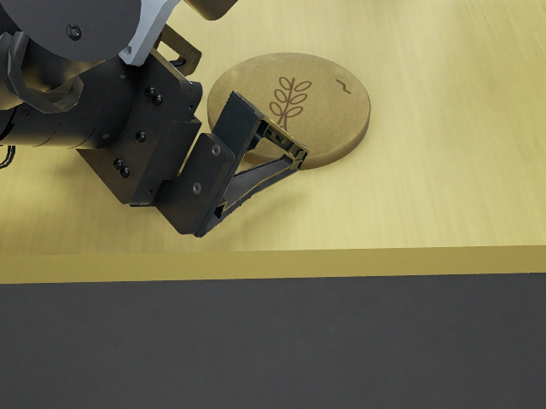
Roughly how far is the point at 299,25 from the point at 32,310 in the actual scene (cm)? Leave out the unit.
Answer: 89.2
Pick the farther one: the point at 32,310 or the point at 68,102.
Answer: point at 32,310
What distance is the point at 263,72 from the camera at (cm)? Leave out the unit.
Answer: 48.6
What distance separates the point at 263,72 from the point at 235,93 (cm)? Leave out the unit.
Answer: 14.7
